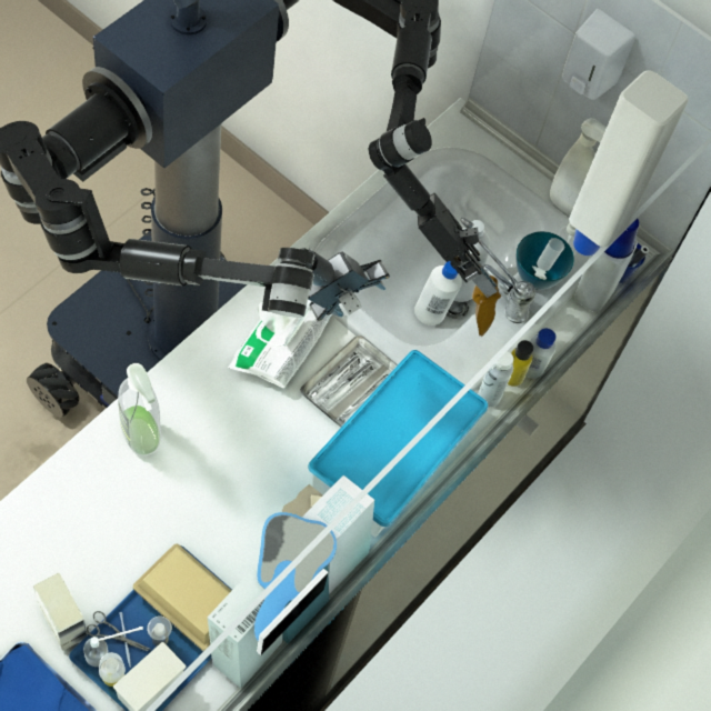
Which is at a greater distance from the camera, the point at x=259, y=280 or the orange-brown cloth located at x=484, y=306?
the orange-brown cloth located at x=484, y=306
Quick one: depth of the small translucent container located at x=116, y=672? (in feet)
approx. 8.2 ft
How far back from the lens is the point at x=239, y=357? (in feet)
approx. 9.5 ft
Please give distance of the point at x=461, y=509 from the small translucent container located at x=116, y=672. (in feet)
approx. 4.4 ft
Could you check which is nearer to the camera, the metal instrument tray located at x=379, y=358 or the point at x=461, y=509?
the metal instrument tray located at x=379, y=358
